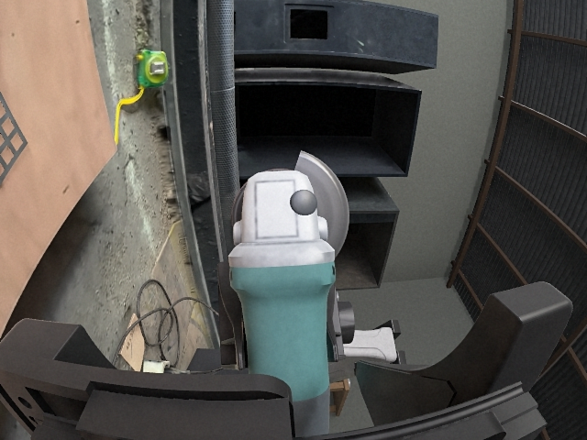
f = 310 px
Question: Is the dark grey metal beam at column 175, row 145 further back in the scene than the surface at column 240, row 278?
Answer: Yes

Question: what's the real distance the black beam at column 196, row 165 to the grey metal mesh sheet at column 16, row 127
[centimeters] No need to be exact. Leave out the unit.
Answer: 47

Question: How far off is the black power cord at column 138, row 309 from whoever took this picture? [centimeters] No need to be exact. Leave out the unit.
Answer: 44

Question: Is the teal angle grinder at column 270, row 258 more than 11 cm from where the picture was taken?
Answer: Yes

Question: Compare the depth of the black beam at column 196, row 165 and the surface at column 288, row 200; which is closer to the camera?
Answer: surface at column 288, row 200

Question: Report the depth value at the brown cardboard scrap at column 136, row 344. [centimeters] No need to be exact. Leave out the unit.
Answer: 42

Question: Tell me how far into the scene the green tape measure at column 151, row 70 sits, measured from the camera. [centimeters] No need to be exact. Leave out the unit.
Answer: 42

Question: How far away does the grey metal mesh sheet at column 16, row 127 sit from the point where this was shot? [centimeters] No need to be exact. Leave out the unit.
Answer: 14

